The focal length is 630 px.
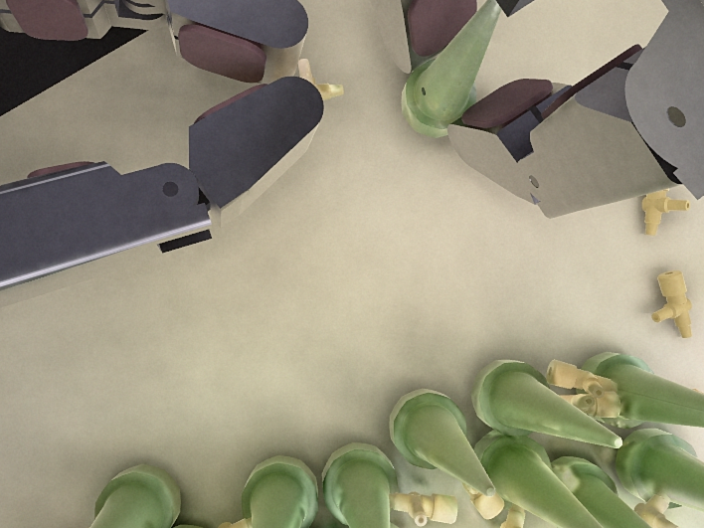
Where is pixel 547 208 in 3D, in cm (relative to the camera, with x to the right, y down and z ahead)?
(6.7, -1.9, 21.5)

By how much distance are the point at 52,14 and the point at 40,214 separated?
2.89 inches

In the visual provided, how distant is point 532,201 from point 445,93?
0.052m

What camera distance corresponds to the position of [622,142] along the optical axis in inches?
6.03

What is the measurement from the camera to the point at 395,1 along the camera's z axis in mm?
228

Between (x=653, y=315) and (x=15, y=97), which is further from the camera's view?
(x=15, y=97)

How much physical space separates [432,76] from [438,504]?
0.160m

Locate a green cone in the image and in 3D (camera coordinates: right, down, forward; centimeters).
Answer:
(500,382), at (5.9, 4.7, 25.1)

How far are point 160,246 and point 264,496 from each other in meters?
0.097

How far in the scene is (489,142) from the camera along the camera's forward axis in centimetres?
22.9

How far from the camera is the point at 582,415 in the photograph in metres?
0.191

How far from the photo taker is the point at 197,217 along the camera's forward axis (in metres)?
0.203

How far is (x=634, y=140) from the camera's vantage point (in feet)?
0.487

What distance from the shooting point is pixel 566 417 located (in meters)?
0.195

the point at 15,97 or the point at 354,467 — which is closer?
the point at 354,467

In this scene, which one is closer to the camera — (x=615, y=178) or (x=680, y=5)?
(x=680, y=5)

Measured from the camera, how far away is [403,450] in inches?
9.86

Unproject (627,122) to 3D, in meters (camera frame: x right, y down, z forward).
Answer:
(0.064, -0.033, 0.147)
